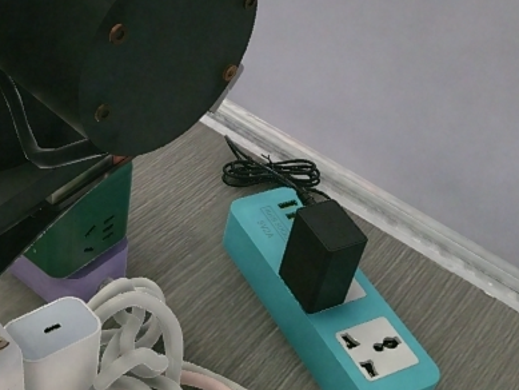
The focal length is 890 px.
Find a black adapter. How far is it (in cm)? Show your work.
Position in the image: (316, 234)
Edges: (310, 313), (335, 200)
Apparent size = sqrt((335 - 310)^2 + (313 - 200)^2) = 116 px
Physical size ≈ 6.3 cm
Distance = focal length * physical size / apparent size = 890 * 6.3 / 116 = 48.3 cm
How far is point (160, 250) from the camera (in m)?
0.55
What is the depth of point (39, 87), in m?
0.20
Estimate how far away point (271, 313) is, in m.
0.52
